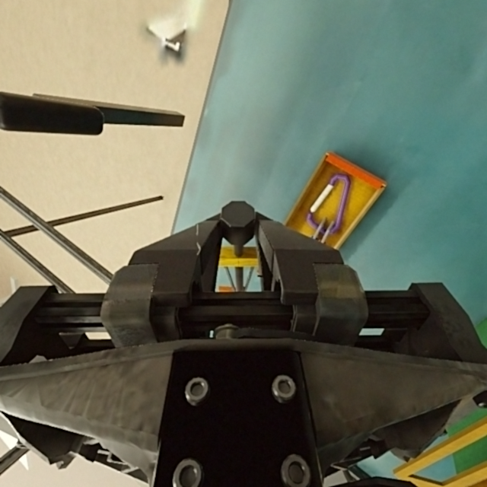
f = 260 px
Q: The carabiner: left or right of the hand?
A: Right.
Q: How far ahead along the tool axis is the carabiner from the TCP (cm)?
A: 15.4cm.
